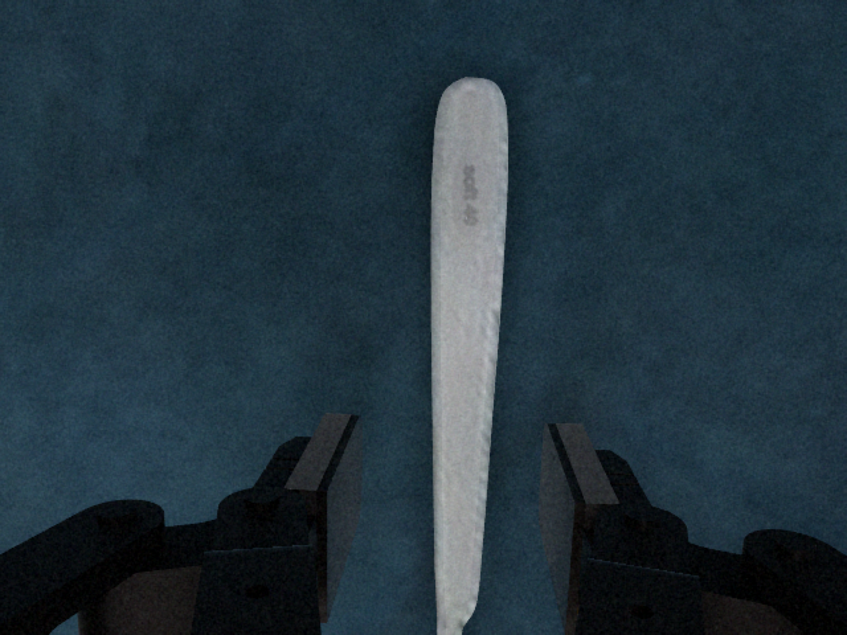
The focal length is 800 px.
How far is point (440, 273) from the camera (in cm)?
16.2
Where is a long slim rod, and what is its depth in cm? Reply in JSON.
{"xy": [465, 125], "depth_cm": 15.5}
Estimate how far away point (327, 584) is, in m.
0.122
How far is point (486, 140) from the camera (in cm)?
15.6
